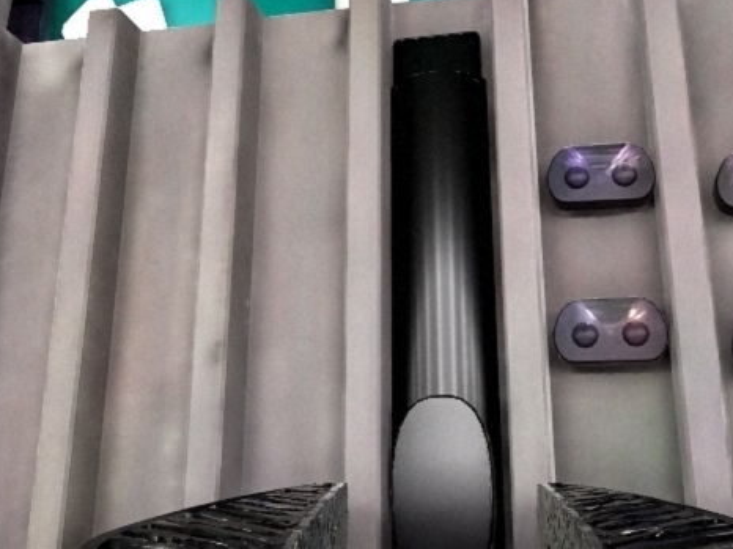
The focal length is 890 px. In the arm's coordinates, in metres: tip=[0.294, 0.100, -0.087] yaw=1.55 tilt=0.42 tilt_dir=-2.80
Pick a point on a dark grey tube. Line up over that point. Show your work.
Dark grey tube: pixel (438, 515)
Spot straight below the gripper: (450, 511)
Error right in the picture ≈ -0.002 m
Error up in the picture ≈ -0.001 m
Picture right, in the arm's axes = (cos(yaw), sin(yaw)) = (cos(1.55), sin(1.55)) = (0.021, 1.000)
Picture up, in the arm's axes = (-sin(yaw), cos(yaw)) = (-1.000, 0.021)
Move = error right × picture right + error up × picture up = -0.002 × (0.021, 1.000) + (-0.001) × (-1.000, 0.021) = (0.001, -0.002) m
Target = tip + move = (0.294, 0.100) + (0.001, -0.002) = (0.295, 0.098) m
Length of the move = √(0.001² + (-0.002)²) = 0.002 m
Lined up already (within 0.02 m)? 0.002 < 0.02, so yes
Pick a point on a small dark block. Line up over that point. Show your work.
Small dark block: pixel (590, 170)
Spot straight below the gripper: (450, 511)
Error right in the picture ≈ 0.030 m
Error up in the picture ≈ 0.068 m
Picture right, in the arm's axes = (cos(yaw), sin(yaw)) = (cos(1.55), sin(1.55)) = (0.021, 1.000)
Picture up, in the arm's axes = (-sin(yaw), cos(yaw)) = (-1.000, 0.021)
Move = error right × picture right + error up × picture up = 0.030 × (0.021, 1.000) + 0.068 × (-1.000, 0.021) = (-0.067, 0.031) m
Target = tip + move = (0.294, 0.100) + (-0.067, 0.031) = (0.227, 0.131) m
Length of the move = √((-0.067)² + 0.031²) = 0.074 m
Lined up already (within 0.02 m)? 0.074 ≥ 0.02, so no
